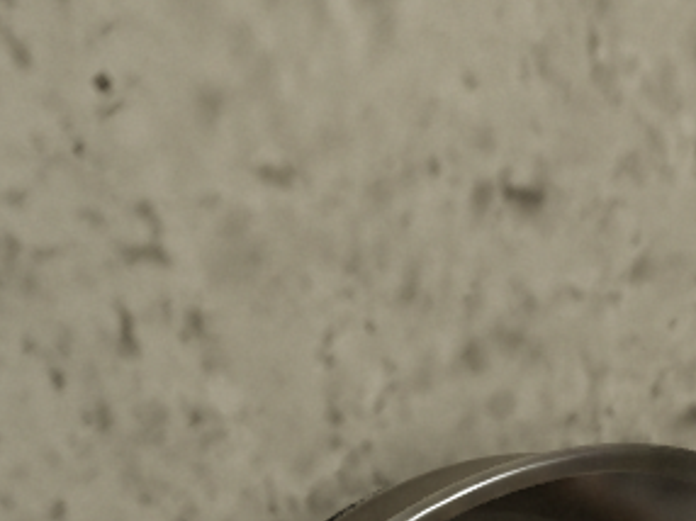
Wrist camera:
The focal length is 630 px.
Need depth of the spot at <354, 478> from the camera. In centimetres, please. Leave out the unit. 10.8
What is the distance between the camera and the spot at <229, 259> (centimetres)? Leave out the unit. 9.8
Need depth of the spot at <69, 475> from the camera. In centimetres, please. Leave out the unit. 8.8
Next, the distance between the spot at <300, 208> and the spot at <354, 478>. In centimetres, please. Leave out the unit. 4.7
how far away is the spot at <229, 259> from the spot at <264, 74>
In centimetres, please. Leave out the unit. 2.7
